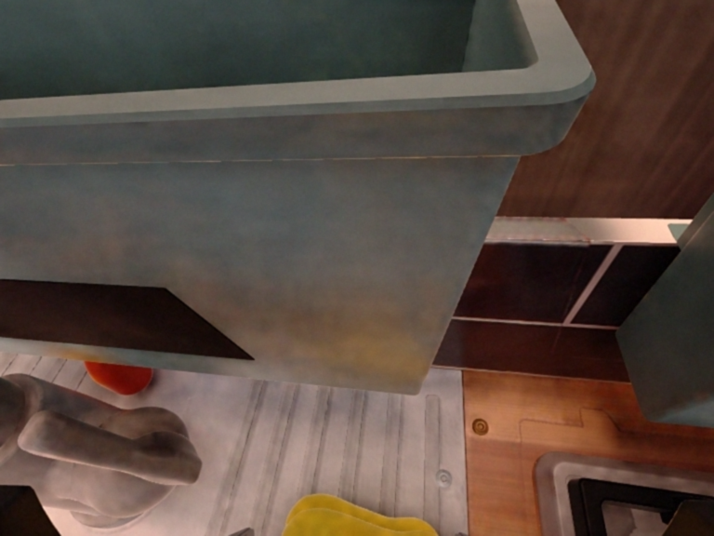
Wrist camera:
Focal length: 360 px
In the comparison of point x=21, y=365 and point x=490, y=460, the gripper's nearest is point x=490, y=460.
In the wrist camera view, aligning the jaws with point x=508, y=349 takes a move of 7 centimetres right and 6 centimetres up.
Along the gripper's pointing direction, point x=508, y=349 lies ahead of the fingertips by 4 centimetres.
